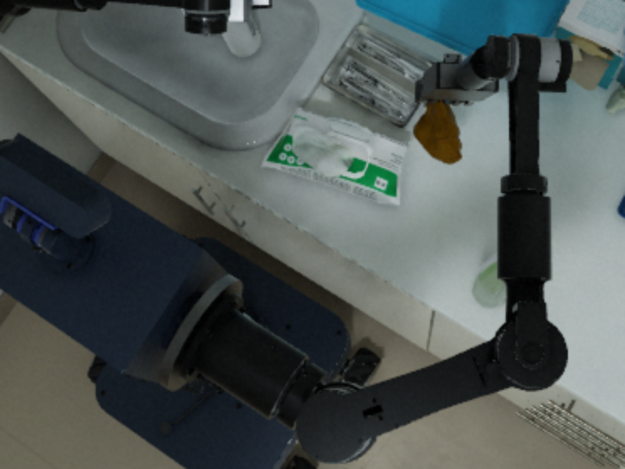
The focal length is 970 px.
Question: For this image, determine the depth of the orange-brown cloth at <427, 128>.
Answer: about 1.60 m

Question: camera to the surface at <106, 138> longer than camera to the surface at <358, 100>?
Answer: yes

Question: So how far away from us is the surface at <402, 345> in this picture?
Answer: about 2.62 m

